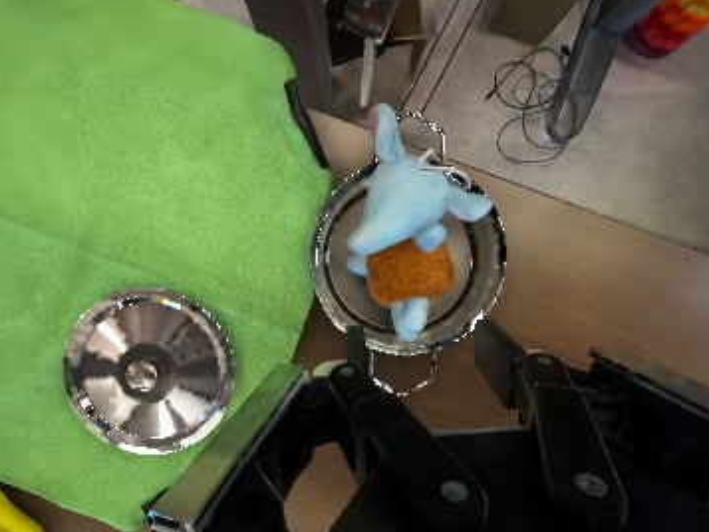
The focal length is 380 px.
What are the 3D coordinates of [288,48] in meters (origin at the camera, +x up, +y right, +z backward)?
(0.269, -0.084, -0.506)

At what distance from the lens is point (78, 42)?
218 millimetres

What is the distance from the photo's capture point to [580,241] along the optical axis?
0.228 m

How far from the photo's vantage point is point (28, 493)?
219 millimetres

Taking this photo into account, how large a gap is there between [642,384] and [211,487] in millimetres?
114

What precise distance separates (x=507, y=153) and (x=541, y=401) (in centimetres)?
93.5

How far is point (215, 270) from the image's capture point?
0.721 ft

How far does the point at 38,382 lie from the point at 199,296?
10.7 centimetres

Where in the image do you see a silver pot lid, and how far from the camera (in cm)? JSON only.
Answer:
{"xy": [159, 386], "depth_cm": 21.2}

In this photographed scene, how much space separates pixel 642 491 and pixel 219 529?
3.28 inches

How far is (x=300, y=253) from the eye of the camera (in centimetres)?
22.1

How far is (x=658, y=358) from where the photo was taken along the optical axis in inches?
9.04

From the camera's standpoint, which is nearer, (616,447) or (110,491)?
(616,447)

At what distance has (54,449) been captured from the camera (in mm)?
217

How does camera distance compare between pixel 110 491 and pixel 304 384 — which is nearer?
pixel 304 384

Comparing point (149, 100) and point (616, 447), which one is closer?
point (616, 447)

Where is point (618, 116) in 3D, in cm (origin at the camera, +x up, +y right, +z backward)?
(33.9, 60.8, -93.4)

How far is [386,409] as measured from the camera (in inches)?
3.68
